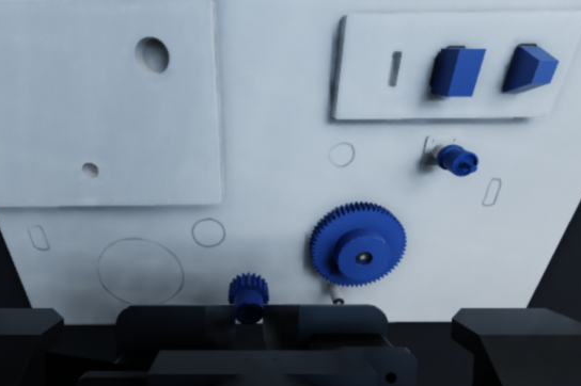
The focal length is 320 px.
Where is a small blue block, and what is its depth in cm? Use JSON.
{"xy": [524, 71], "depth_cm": 15.8}
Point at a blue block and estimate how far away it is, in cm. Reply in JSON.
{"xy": [457, 77], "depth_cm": 15.3}
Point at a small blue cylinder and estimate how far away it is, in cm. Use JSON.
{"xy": [457, 156], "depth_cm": 17.0}
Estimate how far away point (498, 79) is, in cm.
16.9
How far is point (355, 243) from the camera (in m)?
0.201
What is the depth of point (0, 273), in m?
0.244
